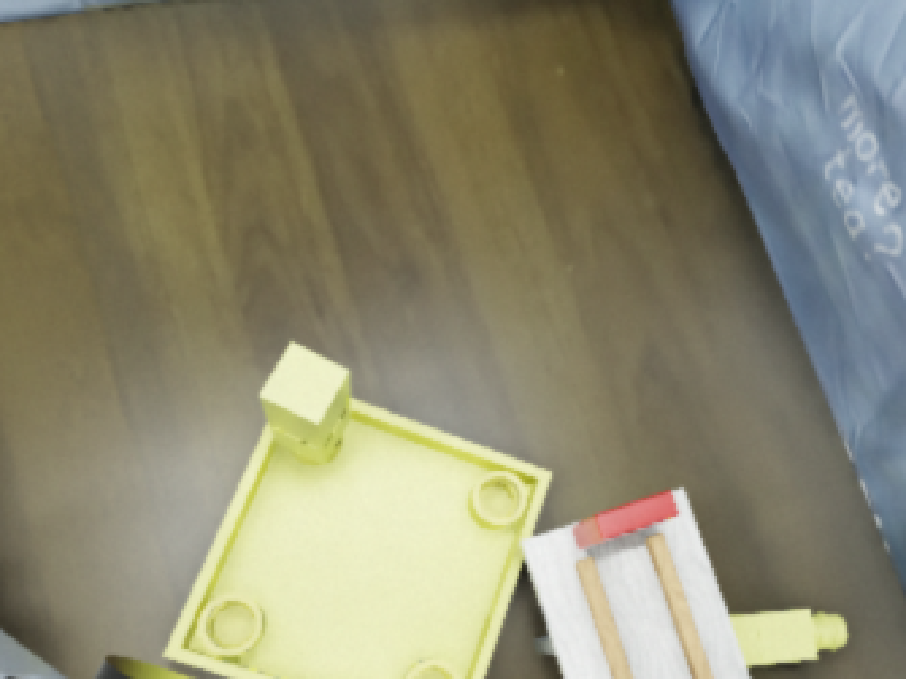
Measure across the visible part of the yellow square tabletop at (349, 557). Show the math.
Actual size ≈ 16.1 cm
Edges: (226, 516), (505, 609)
Apparent size = √((505 − 226)² + (609 − 516)²) = 294 px
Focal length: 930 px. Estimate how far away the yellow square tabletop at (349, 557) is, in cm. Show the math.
Depth = focal length × actual size / apparent size = 930 × 16.1 / 294 = 50.9 cm
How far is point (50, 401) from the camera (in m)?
0.522
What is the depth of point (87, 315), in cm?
53.9
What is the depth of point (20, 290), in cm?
53.3
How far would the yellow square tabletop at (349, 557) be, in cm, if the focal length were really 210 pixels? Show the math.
Depth = focal length × actual size / apparent size = 210 × 16.1 / 294 = 11.5 cm
